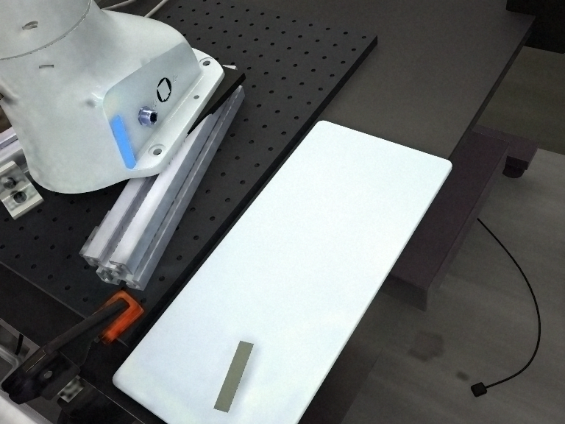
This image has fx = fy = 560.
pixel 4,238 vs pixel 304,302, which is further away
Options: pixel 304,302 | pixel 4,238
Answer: pixel 4,238
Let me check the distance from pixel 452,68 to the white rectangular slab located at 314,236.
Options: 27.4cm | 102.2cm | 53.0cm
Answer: 27.4cm
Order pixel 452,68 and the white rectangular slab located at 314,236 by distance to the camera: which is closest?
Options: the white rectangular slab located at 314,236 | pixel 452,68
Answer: the white rectangular slab located at 314,236
